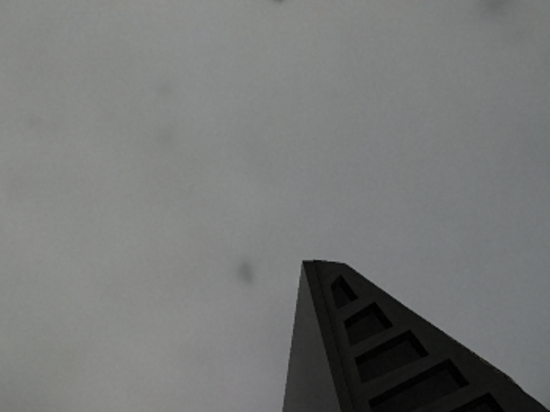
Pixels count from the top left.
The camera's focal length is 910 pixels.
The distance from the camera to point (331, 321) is 8.7 centimetres.
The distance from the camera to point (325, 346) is 8.4 centimetres.
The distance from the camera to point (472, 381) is 8.2 centimetres.
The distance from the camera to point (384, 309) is 8.9 centimetres.
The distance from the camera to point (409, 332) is 8.7 centimetres.
